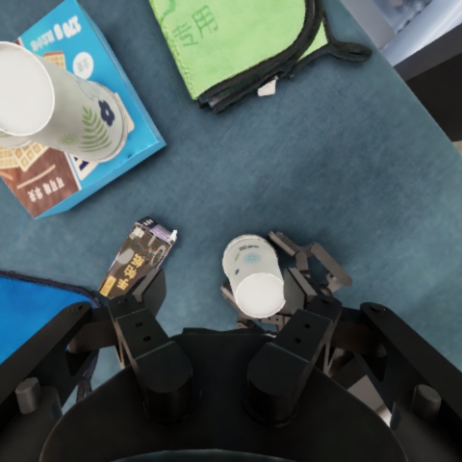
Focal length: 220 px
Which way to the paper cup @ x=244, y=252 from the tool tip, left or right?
Right

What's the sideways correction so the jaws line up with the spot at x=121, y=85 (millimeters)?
Left 96 mm

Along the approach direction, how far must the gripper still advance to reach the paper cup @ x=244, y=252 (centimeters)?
8.8 cm

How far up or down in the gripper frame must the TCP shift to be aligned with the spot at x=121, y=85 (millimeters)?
Up 153 mm

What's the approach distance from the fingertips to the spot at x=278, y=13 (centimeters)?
10.1 cm

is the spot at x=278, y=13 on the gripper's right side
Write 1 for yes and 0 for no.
1

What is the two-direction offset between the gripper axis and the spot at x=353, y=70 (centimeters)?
Right 14.0 cm, up 18.4 cm

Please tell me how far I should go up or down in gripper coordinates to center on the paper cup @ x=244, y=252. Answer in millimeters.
Down 11 mm

